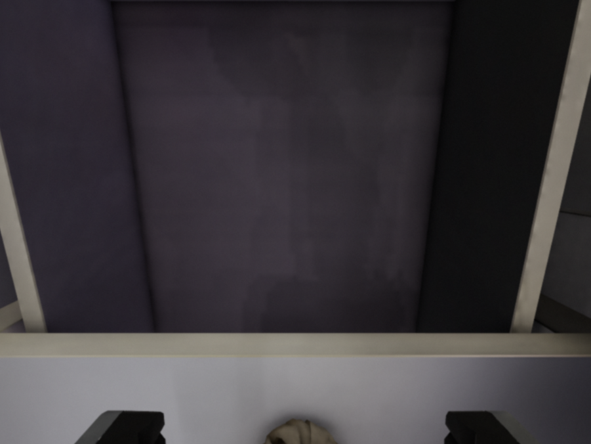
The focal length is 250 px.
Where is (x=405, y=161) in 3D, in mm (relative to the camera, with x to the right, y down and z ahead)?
(130, -73, 294)

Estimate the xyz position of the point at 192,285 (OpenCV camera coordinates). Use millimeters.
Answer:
(-137, 84, 327)

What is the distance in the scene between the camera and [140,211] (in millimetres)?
305

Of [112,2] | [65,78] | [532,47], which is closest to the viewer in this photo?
[532,47]

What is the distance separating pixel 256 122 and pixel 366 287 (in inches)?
9.80

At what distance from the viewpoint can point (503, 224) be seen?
200 mm

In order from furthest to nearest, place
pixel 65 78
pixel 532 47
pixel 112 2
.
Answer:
pixel 112 2, pixel 65 78, pixel 532 47

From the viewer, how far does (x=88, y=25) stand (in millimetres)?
229

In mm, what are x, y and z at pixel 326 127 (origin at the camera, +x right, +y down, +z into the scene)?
(36, -109, 285)

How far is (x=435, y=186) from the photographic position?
0.296 m

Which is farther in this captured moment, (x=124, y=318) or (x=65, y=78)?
(x=124, y=318)

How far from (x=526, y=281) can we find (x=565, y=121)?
11.1 centimetres

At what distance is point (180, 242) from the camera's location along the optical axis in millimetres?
314

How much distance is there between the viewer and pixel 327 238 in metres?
0.314

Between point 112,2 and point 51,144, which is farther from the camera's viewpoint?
point 112,2

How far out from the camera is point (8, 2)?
0.164 meters

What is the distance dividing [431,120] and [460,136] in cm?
4.7

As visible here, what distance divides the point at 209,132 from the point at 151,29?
4.67 inches

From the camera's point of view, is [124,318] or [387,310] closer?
[124,318]

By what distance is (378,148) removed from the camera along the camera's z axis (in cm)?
29.1

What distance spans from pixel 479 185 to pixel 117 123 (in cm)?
37.2

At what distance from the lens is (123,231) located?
0.278 m

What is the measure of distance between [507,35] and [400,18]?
4.38 inches
